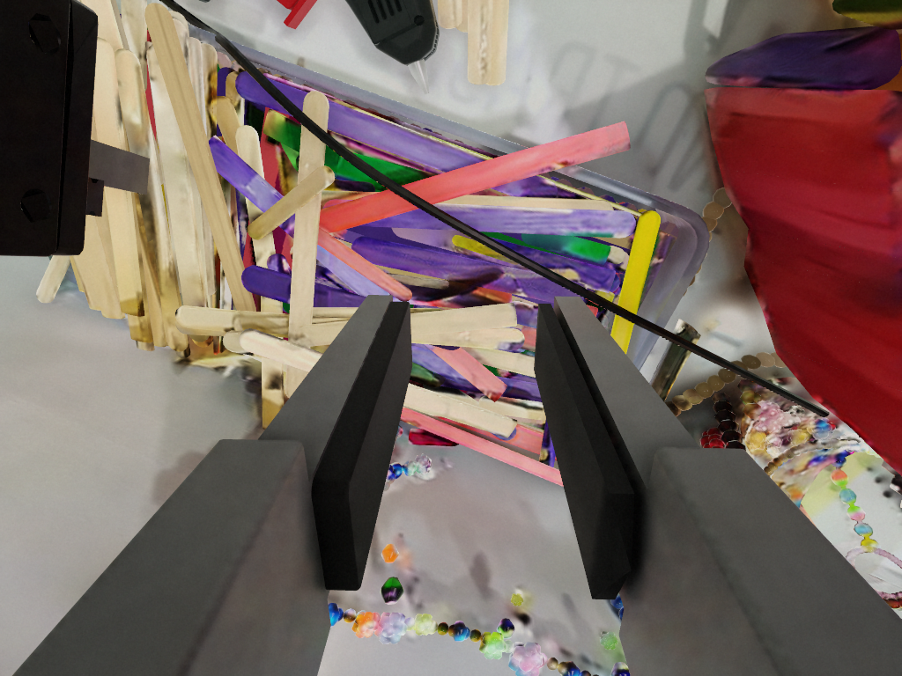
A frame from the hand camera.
Q1. Need the left-right offset of the wooden popsicle stick at pixel (195, 134) wrt the fingertips. Round it.
A1. Maybe 11 cm left.

Q2. Does the dark purple stick at pixel (271, 280) appear on the right-hand side relative to the gripper? (Y/N)
A2. N

Q3. Is the purple stick at pixel (265, 197) still farther away than 8 cm along the line the tool tip is pointing? (Y/N)
A3. Y

